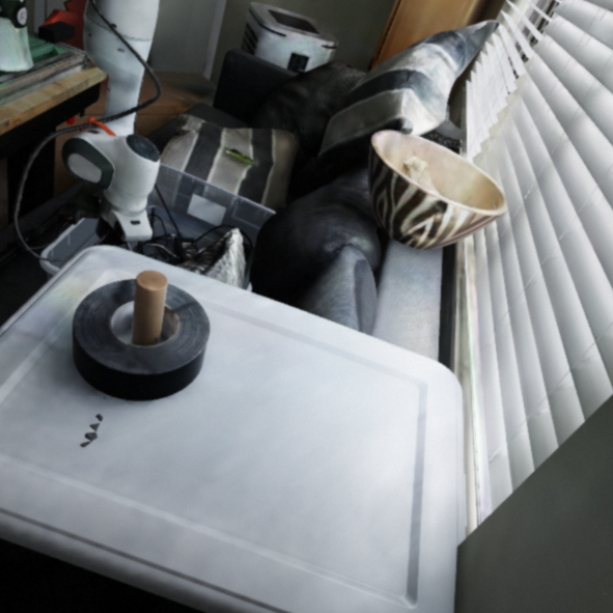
Of the wooden handle located at (x=142, y=332) and the grey striped pillow located at (x=429, y=62), the more distant from the viewpoint is the grey striped pillow.
The tangled black cables located at (x=188, y=244) sit 139.6 centimetres from the camera.
Point (x=400, y=113) sits 118.4 centimetres from the camera.
Measured from the camera, point (x=98, y=432) is 55.6 centimetres away.
In this image, the depth of point (x=213, y=172) is roughly 152.7 centimetres.
The picture puts point (x=367, y=524) at a depth of 56.6 centimetres.
Relative to the camera, point (x=269, y=187) sits at a depth of 156.8 centimetres.
Between point (x=103, y=443) and point (x=355, y=417), the lens is nearest to point (x=103, y=443).
